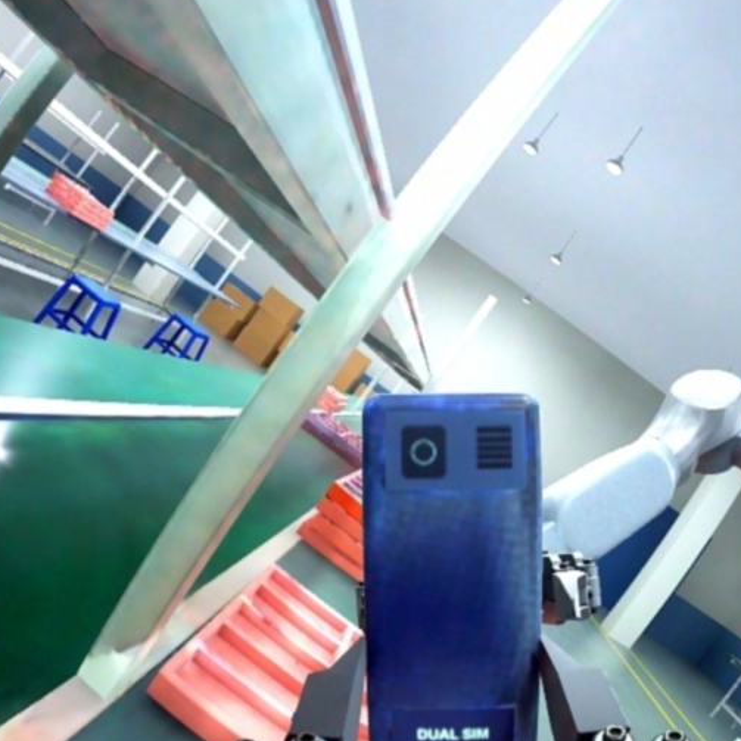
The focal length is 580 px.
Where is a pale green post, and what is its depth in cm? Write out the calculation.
Position in the image: (296, 363)
Endpoints: (328, 288), (374, 321)
Apparent size = √((374 − 328)² + (321 − 288)²) = 57 px
Physical size ≈ 4.2 cm
Depth = focal length × physical size / apparent size = 580 × 4.2 / 57 = 42.7 cm
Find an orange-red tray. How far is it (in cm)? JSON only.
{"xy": [333, 531], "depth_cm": 110.3}
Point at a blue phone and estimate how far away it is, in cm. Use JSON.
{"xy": [488, 625], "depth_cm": 16.2}
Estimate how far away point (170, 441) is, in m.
1.108
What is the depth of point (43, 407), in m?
0.778
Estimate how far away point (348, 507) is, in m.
1.111
